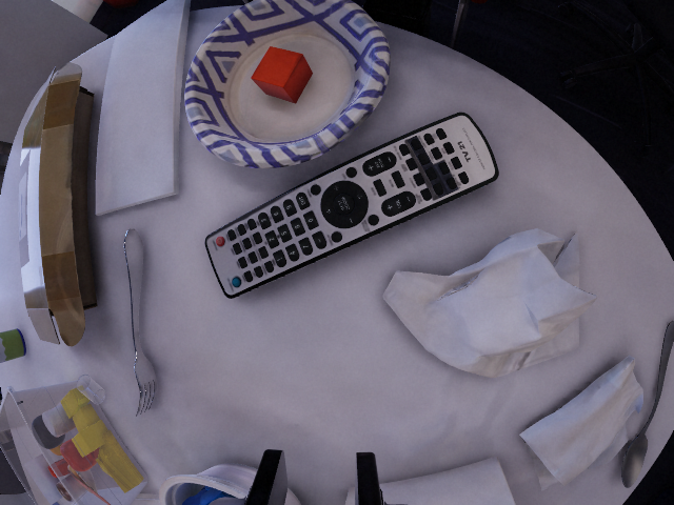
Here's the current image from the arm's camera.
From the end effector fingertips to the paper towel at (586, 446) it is twenty-three centimetres.
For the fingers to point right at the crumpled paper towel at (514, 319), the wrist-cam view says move up.
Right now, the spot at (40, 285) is thirty-two centimetres from the gripper tips.
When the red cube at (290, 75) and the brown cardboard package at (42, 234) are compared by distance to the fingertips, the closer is the red cube.
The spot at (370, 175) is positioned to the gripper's right.
